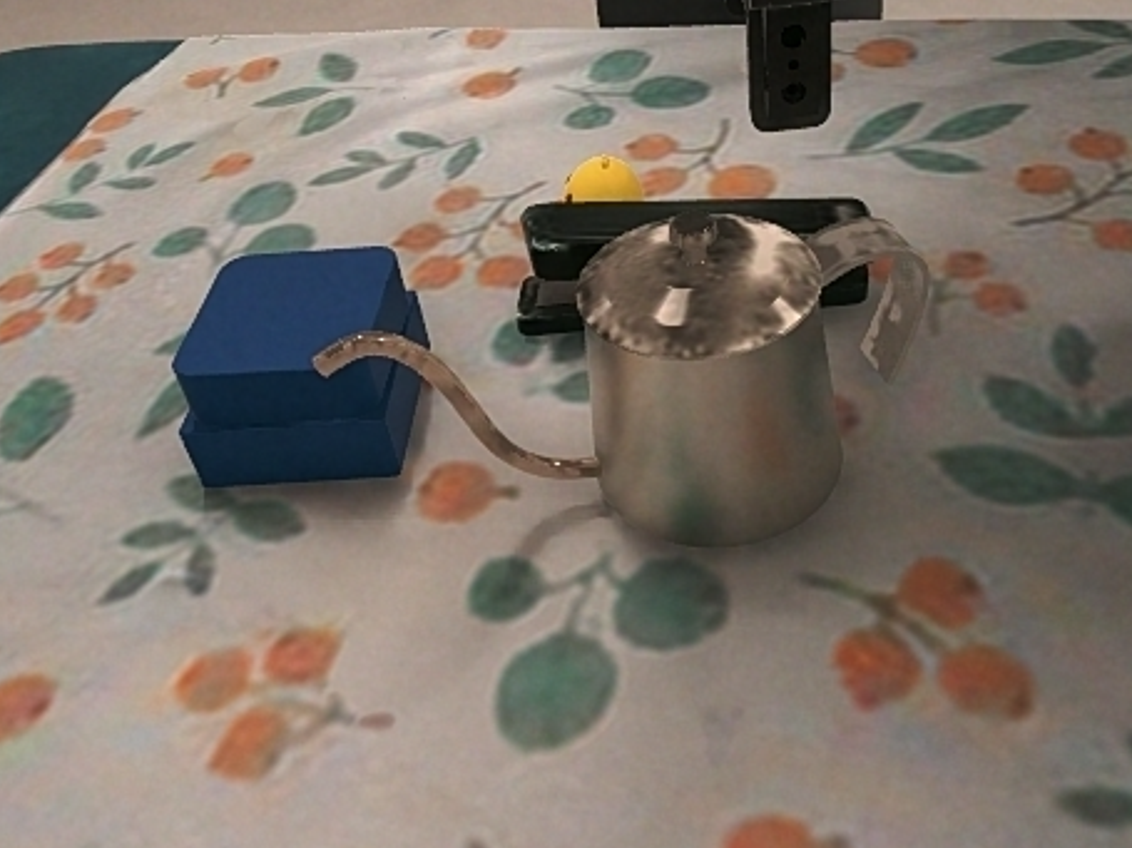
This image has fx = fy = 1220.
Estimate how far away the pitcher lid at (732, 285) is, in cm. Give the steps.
Actual span ~ 6.4 cm
Opposite edges: (577, 285), (821, 285)
Span in pixels = 821 - 577 = 244 px
Depth = focal length * actual span / span in pixels = 1220 * 6.4 / 244 = 32.0 cm
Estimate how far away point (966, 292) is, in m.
0.418
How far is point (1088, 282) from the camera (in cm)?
41.2
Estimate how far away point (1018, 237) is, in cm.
43.7
